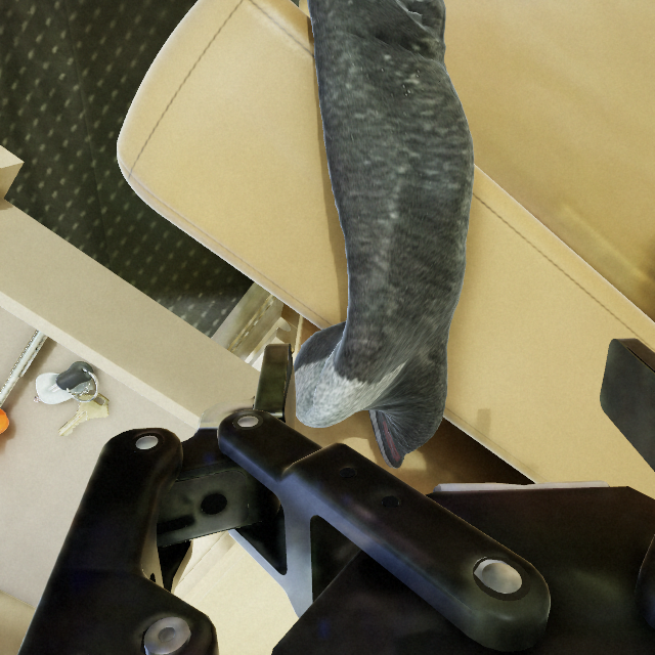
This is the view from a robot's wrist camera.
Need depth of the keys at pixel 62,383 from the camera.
Approximately 44cm.
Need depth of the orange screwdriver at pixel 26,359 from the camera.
Approximately 42cm.
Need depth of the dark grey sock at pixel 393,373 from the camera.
Approximately 24cm.
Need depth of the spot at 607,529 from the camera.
Approximately 9cm.
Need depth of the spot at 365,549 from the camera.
Approximately 8cm.
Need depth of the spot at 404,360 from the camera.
Approximately 24cm.
